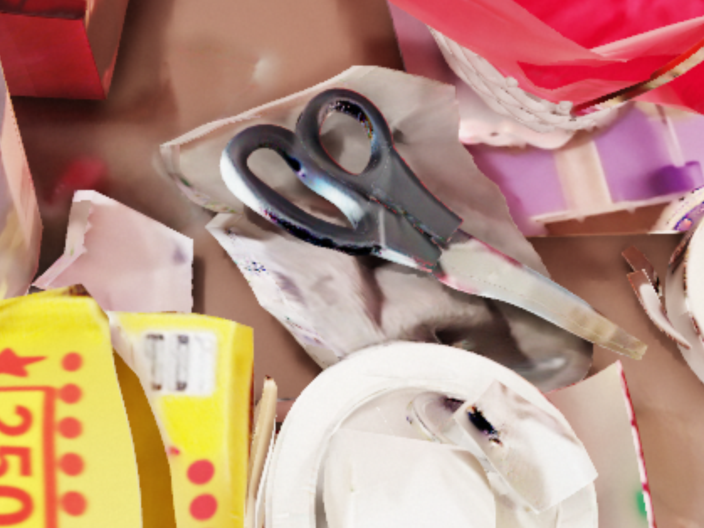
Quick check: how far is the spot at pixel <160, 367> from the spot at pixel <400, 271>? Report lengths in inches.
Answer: 4.5in
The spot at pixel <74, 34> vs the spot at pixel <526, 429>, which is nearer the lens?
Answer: The spot at pixel <526, 429> is nearer the lens.
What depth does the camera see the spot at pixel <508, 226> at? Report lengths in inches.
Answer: The camera is 14.3in from the spot at pixel <508, 226>.
